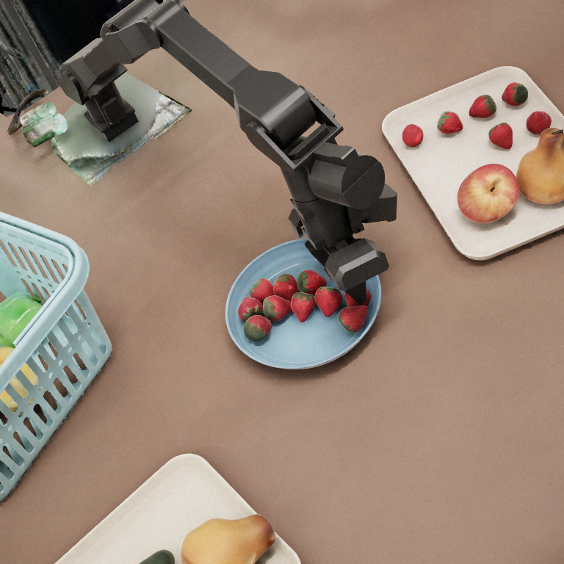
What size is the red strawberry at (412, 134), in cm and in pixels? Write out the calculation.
Actual span: about 3.1 cm
Endpoints: (407, 145), (417, 125)
Span in pixels = sqrt((417 - 407)^2 + (145 - 125)^2) = 22 px
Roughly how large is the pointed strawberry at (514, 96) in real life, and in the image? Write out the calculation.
Actual span: about 3.2 cm
Endpoints: (510, 105), (521, 83)
Span in pixels = sqrt((521 - 510)^2 + (105 - 83)^2) = 25 px
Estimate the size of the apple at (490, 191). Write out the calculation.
Actual span: about 7.8 cm
Endpoints: (461, 211), (514, 176)
Span in pixels = sqrt((514 - 461)^2 + (211 - 176)^2) = 64 px
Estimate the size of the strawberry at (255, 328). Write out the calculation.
Actual span: about 3.3 cm
Endpoints: (247, 337), (266, 318)
Span in pixels = sqrt((266 - 247)^2 + (337 - 318)^2) = 27 px
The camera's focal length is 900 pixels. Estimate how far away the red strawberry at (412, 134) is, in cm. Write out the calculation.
Depth = focal length * actual span / span in pixels = 900 * 3.1 / 22 = 126.8 cm
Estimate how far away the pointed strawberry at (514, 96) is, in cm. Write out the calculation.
Depth = focal length * actual span / span in pixels = 900 * 3.2 / 25 = 115.2 cm
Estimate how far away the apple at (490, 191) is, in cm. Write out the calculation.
Depth = focal length * actual span / span in pixels = 900 * 7.8 / 64 = 109.7 cm
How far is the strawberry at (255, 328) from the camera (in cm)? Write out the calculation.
Depth = focal length * actual span / span in pixels = 900 * 3.3 / 27 = 110.0 cm
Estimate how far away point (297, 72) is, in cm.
143.0
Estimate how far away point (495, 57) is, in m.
1.343
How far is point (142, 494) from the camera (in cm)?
103.0
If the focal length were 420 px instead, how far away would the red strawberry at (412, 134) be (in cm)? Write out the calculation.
Depth = focal length * actual span / span in pixels = 420 * 3.1 / 22 = 59.2 cm
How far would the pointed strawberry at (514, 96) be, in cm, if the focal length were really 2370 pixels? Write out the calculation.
Depth = focal length * actual span / span in pixels = 2370 * 3.2 / 25 = 303.4 cm
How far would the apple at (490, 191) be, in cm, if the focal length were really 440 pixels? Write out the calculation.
Depth = focal length * actual span / span in pixels = 440 * 7.8 / 64 = 53.6 cm
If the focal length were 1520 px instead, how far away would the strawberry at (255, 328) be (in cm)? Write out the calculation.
Depth = focal length * actual span / span in pixels = 1520 * 3.3 / 27 = 185.8 cm
